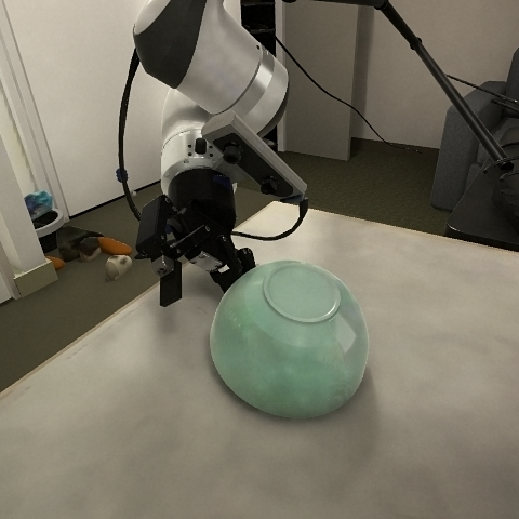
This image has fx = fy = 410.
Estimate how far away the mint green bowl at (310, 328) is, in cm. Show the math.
True size ≈ 13.4 cm
Edges: (214, 319), (367, 357)
Size in pixels = √((367 - 214)² + (357 - 319)²) = 158 px
Depth = focal length × true size / size in pixels = 410 × 13.4 / 158 = 34.8 cm
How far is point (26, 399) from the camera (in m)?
0.371
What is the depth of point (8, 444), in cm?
33.2
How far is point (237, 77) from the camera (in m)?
0.432
